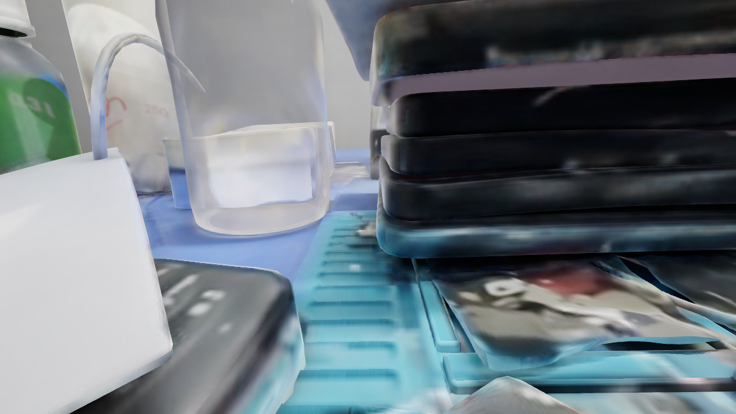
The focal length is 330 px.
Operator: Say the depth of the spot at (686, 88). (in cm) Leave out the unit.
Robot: 7.0
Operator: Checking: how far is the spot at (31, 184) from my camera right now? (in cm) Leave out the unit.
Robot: 10.2
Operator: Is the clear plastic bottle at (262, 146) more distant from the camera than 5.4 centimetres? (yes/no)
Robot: Yes
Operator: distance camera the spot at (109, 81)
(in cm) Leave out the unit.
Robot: 17.4
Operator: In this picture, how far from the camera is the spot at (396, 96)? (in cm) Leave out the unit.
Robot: 11.0
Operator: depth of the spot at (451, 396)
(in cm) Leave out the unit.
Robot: 4.5
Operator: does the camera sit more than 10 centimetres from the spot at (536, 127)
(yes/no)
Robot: No
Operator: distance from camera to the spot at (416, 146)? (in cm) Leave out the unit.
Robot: 7.4
